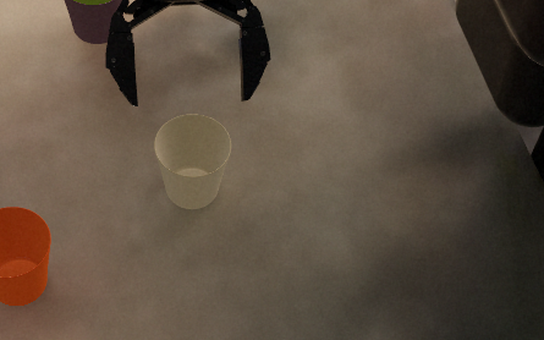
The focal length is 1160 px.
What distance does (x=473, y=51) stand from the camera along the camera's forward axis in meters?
1.154

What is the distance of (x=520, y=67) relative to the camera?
105.3cm

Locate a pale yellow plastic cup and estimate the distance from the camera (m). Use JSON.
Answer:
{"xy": [188, 173], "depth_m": 1.281}

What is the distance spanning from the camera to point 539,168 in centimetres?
147.5

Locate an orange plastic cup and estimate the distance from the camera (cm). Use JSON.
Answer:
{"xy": [15, 241], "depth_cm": 118.8}

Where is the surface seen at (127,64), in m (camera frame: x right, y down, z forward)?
(-0.146, -0.107, 1.168)

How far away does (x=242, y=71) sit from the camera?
3.878 ft

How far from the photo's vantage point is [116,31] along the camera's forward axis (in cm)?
116.5

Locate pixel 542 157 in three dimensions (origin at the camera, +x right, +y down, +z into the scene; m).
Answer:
(0.341, -0.016, 1.461)

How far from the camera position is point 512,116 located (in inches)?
43.89

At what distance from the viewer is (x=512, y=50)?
1048 millimetres

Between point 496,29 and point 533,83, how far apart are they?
6.1cm

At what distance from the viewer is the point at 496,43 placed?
1082 millimetres
